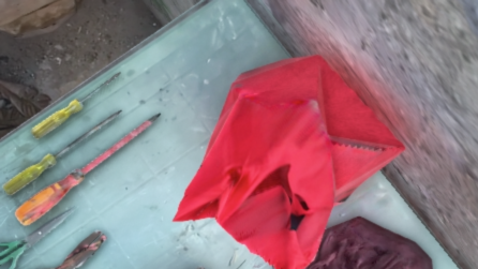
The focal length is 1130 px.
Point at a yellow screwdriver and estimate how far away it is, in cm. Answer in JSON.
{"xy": [20, 178], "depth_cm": 160.8}
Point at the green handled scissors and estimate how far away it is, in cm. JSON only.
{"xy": [28, 242], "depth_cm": 160.0}
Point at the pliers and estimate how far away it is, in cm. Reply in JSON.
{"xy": [68, 265], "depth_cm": 158.8}
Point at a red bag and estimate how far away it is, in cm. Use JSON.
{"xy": [270, 158], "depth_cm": 139.8}
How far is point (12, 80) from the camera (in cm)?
241.4
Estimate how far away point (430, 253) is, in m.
1.608
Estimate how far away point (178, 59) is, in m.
1.677
